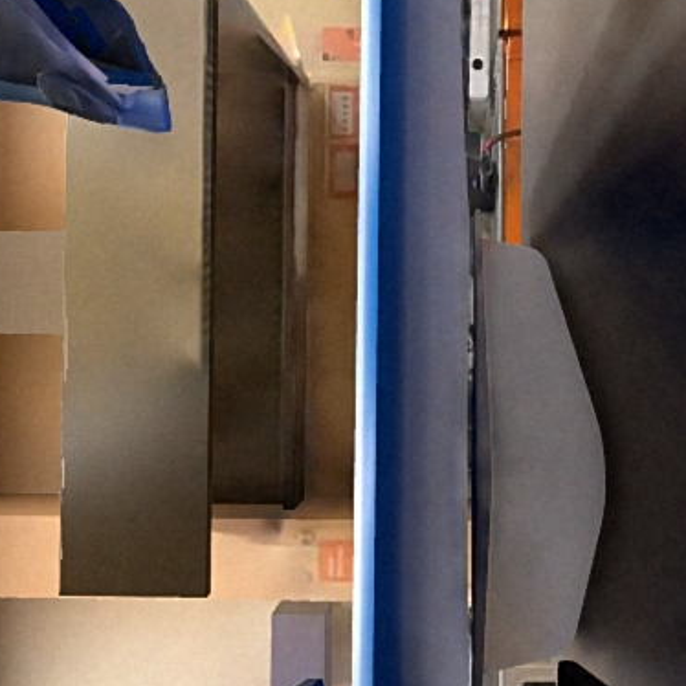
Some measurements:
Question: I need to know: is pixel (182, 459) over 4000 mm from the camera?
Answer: no

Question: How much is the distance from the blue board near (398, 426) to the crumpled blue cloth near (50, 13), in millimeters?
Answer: 344 mm

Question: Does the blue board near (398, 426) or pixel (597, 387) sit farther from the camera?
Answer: pixel (597, 387)

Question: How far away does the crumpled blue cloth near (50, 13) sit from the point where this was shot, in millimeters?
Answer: 290 mm

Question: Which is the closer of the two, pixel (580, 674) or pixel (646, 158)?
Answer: pixel (580, 674)

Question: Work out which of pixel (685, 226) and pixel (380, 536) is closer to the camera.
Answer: pixel (380, 536)

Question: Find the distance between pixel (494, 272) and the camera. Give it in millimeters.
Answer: 371 mm

